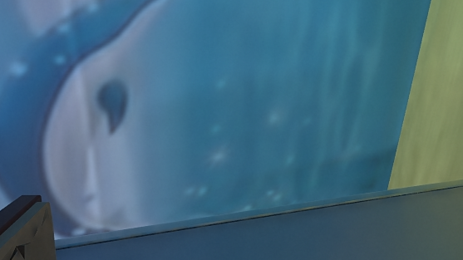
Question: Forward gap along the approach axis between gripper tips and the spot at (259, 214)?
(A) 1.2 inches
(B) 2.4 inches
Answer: B

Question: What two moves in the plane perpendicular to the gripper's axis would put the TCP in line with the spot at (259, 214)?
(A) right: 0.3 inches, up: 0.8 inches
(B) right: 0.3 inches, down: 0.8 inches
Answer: B

